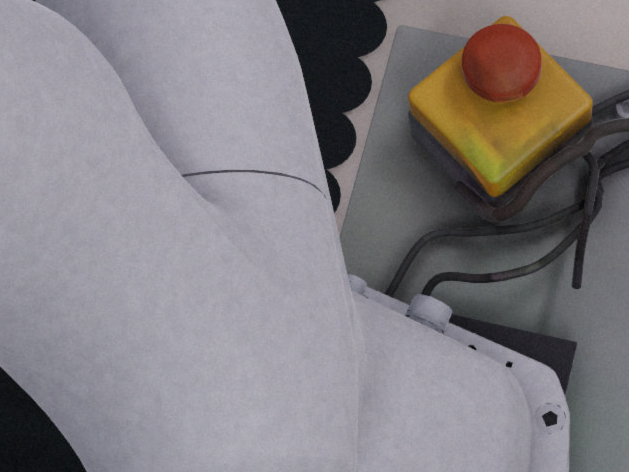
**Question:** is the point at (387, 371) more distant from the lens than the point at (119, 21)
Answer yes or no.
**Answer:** yes

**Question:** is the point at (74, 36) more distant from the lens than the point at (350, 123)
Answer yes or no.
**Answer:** no

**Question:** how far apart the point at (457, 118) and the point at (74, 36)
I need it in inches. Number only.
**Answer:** 18.6

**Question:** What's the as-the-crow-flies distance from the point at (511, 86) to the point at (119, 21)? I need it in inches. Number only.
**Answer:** 14.5

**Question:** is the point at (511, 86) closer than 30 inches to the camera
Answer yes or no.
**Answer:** no

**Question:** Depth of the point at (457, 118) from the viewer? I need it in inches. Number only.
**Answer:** 44.3

